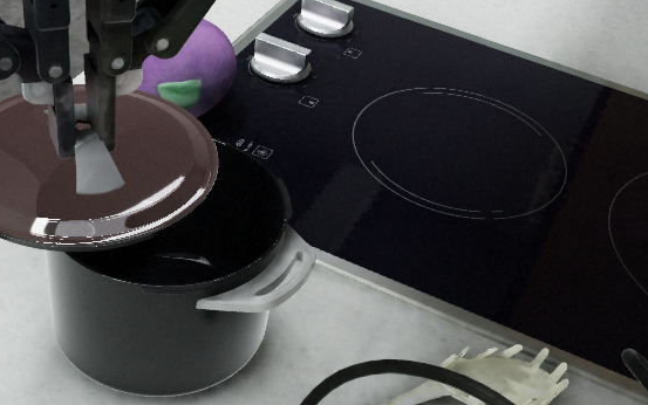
From this vantage point, how far off is the hob knob at pixel (x=327, y=14)? Roughly is fine. -> 76 cm
So how far away from us is the pasta server at pixel (x=529, y=392) in this picture? Roughly is fine. -> 52 cm
Which of these two is further from the camera: the point at (x=251, y=300), the point at (x=297, y=179)? -> The point at (x=297, y=179)
At what distance from the camera does the point at (x=253, y=205) appear? Roughly is fine. -> 53 cm
Can you tell if the point at (x=8, y=355) is more than 20 cm away from the camera? (Y/N) -> Y
Which has the larger distance to the camera, the point at (x=554, y=370) or the point at (x=605, y=89)? -> The point at (x=605, y=89)
